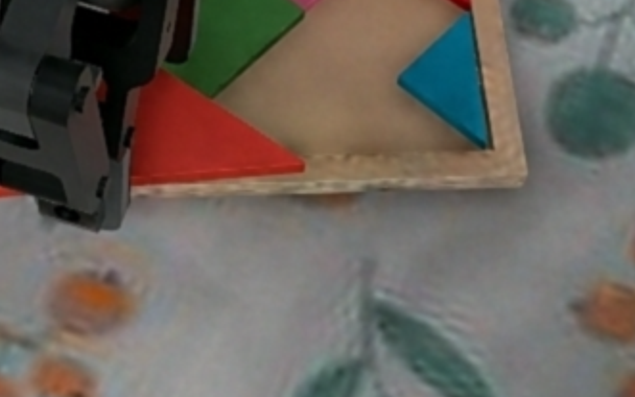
[INFO] 3D distance between point (526,351) and point (311,29): 12.2 centimetres
[INFO] direct distance point (188,123)–point (173,110): 0.6 centimetres
[INFO] farther object (point (582,18) | point (173,110)): point (582,18)
[INFO] distance between point (582,18) and point (499,179): 7.2 centimetres
